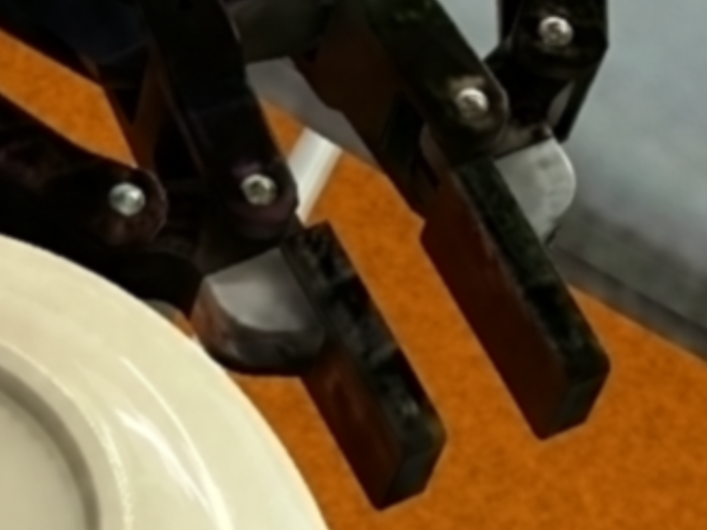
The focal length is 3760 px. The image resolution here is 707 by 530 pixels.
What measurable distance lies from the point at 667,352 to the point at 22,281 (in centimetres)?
99.5

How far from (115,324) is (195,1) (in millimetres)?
110

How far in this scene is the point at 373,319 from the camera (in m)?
0.537

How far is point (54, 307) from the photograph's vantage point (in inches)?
17.53

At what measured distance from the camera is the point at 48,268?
17.85 inches

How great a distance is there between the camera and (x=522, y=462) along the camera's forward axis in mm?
1396

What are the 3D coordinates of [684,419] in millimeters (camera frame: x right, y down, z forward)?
(125, 58, 1415)

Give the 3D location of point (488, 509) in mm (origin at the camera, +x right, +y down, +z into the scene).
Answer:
(50, 90, 1384)

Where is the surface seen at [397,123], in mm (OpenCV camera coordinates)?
(7, -22, 575)

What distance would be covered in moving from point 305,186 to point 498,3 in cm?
68.1

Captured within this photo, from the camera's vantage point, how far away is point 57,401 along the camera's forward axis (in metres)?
0.431

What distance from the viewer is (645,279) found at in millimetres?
745

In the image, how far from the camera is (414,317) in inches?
55.94

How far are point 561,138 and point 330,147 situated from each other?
27.61 inches

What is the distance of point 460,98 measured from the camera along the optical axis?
553 millimetres

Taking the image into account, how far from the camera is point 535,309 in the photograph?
54.1cm
